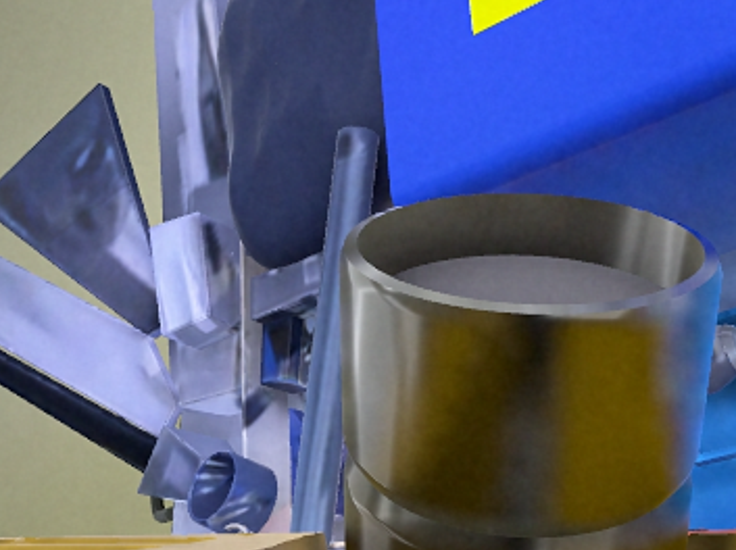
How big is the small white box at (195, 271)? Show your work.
Real size ≈ 5.9 cm
Endpoints: (193, 212), (198, 349)
Size in pixels = √((198 − 193)² + (349 − 212)²) = 137 px
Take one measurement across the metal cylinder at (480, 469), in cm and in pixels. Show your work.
Real size ≈ 2.0 cm
Endpoints: (344, 469), (691, 469)
Size in pixels = 691 − 344 = 347 px
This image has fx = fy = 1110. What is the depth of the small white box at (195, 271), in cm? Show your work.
Distance = focal length × real size / size in pixels = 1110 × 5.9 / 137 = 47.8 cm
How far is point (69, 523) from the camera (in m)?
1.912
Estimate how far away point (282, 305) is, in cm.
44.9
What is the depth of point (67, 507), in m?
1.929
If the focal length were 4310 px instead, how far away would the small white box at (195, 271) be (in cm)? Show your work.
Distance = focal length × real size / size in pixels = 4310 × 5.9 / 137 = 185.6 cm
